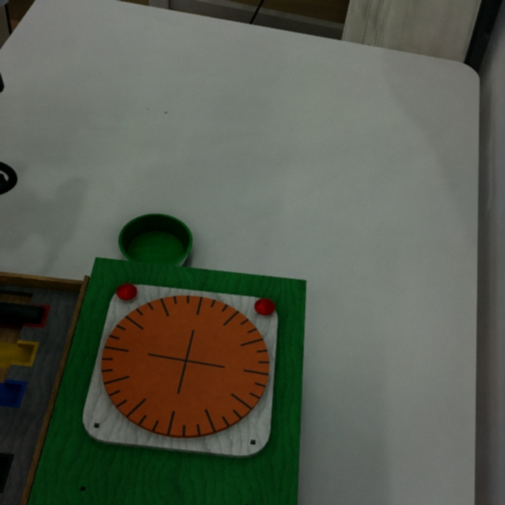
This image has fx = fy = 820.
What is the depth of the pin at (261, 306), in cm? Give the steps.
True size ≈ 1.6 cm
Edges: (254, 306), (275, 306)
Size in pixels = 275 - 254 = 21 px
Depth = focal length × true size / size in pixels = 820 × 1.6 / 21 = 62.5 cm
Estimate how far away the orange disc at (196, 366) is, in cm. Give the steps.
True size ≈ 11.9 cm
Edges: (101, 366), (269, 366)
Size in pixels = 269 - 101 = 168 px
Depth = focal length × true size / size in pixels = 820 × 11.9 / 168 = 58.1 cm
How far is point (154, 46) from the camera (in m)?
1.042
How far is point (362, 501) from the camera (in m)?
0.652
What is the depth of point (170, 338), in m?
0.597
